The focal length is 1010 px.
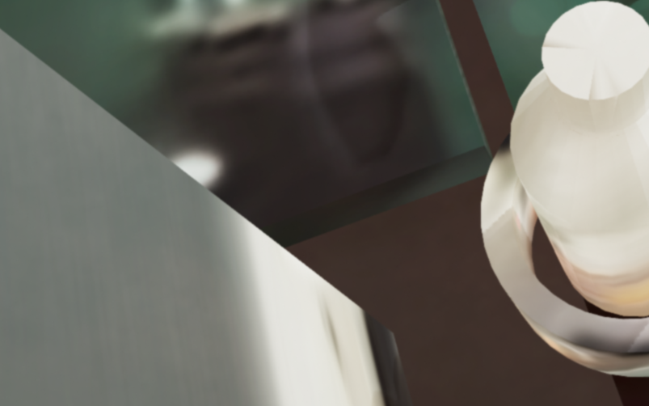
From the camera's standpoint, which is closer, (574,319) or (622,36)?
(622,36)

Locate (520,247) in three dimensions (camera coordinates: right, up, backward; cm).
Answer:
(7.0, -1.6, -36.1)

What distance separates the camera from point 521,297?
34.2 cm

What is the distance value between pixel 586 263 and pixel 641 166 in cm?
6.4

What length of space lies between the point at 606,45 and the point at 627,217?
0.05 meters

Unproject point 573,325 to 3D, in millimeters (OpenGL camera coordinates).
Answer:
(82, -41, -333)

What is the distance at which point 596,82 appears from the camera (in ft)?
0.77

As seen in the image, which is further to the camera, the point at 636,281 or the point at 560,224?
the point at 636,281

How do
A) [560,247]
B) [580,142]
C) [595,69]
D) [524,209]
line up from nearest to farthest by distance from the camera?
[595,69]
[580,142]
[560,247]
[524,209]

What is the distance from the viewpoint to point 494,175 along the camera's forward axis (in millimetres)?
359

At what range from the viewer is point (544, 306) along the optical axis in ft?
1.11

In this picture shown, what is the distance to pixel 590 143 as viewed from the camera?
0.839 feet

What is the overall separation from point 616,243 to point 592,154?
0.129 feet

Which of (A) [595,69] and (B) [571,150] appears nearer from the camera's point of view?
(A) [595,69]

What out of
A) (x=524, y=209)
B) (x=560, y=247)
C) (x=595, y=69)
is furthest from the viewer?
(x=524, y=209)

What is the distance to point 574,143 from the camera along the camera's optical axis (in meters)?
0.26

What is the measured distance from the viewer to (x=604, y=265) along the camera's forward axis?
1.018 ft

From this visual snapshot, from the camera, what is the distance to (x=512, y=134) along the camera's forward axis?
290 mm

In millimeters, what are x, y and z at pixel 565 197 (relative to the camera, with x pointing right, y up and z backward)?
(65, 1, -273)

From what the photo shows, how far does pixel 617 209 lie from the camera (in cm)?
26.8

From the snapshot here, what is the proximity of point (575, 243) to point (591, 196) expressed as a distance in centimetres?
3.4

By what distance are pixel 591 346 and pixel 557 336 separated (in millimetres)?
12
